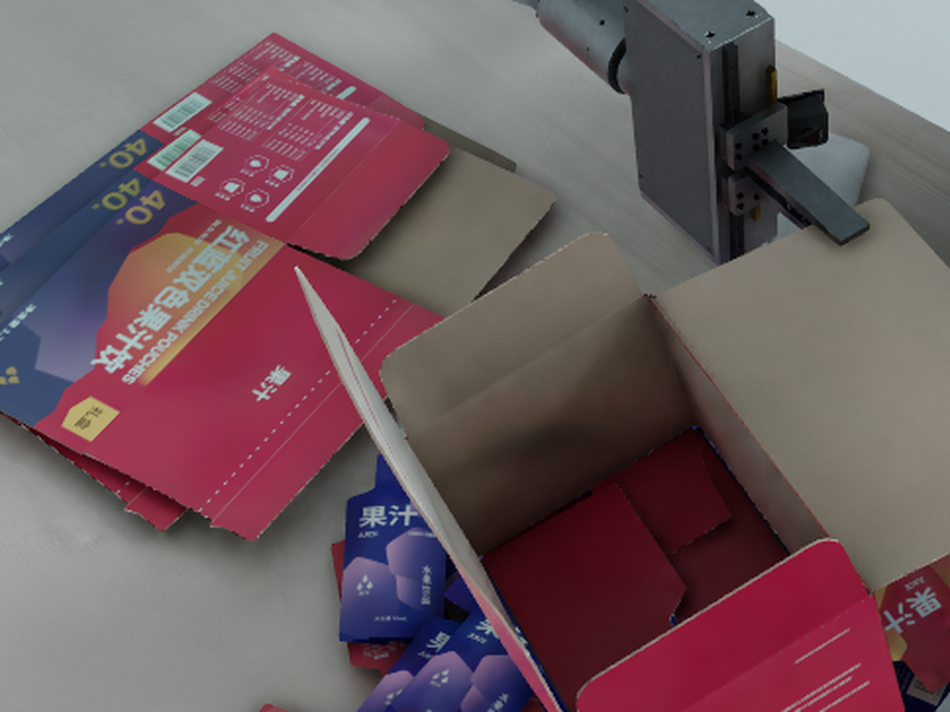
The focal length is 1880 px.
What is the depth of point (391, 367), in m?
0.962
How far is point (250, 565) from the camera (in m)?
1.228
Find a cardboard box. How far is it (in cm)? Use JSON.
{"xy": [943, 401], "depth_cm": 93.5}
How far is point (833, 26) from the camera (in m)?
2.629
